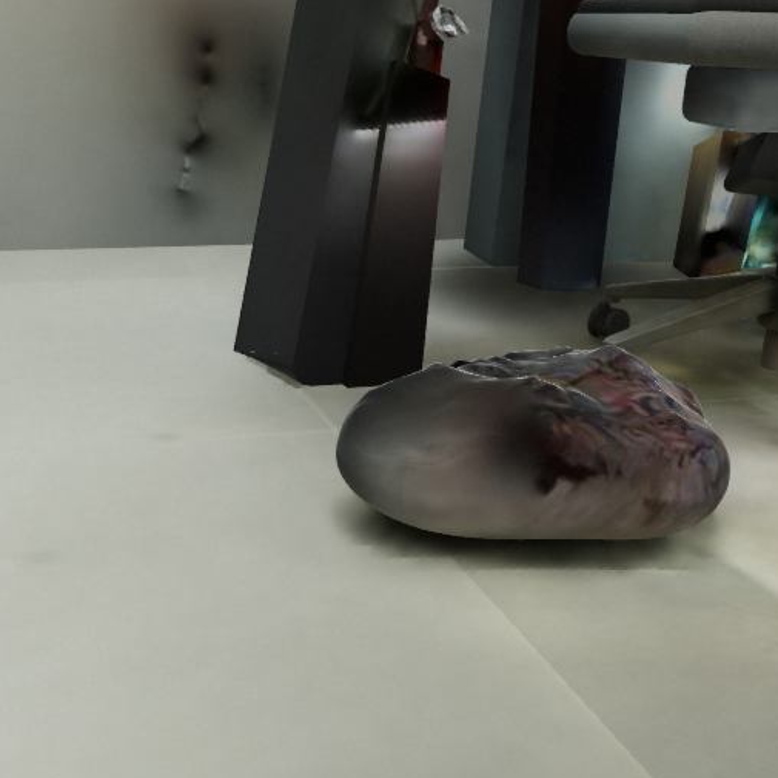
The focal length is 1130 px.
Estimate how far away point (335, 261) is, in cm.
166.0
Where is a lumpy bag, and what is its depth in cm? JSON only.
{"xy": [489, 462], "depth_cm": 111.6}
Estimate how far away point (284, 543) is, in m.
1.20
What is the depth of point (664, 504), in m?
1.13
